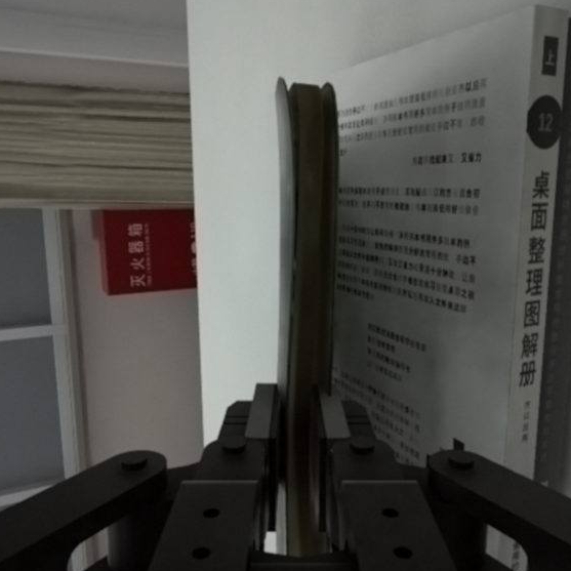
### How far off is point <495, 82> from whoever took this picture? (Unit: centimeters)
17.0 cm

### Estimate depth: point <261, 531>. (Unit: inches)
4.4 in

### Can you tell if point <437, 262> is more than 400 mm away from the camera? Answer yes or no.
no

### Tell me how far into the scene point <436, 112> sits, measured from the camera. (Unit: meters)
0.195 m

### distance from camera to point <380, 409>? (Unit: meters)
0.241 m

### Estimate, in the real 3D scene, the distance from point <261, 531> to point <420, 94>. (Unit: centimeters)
15.6 cm

